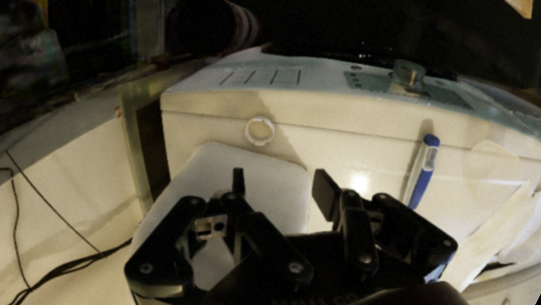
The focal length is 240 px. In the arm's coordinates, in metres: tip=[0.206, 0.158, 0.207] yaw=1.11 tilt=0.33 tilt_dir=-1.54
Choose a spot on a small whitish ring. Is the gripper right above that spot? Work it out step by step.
Small whitish ring: pixel (255, 126)
Going straight down, the gripper lands at: (290, 122)
Offset right in the image ~ -0.040 m
Offset up in the image ~ -0.011 m
Image right, in the arm's axes = (cos(yaw), sin(yaw)) = (cos(1.11), sin(1.11)) = (0.445, 0.896)
Image up, in the arm's axes = (-sin(yaw), cos(yaw)) = (-0.896, 0.445)
Move = offset right * image right + offset up * image up = -0.040 * (0.445, 0.896) + (-0.011) * (-0.896, 0.445) = (-0.008, -0.041) m
Goal = tip + move = (0.206, 0.158) + (-0.008, -0.041) = (0.198, 0.117) m
Length of the move = sqrt((-0.008)**2 + (-0.041)**2) = 0.042 m
Lined up (within 0.02 m)? 0.042 >= 0.02, so no
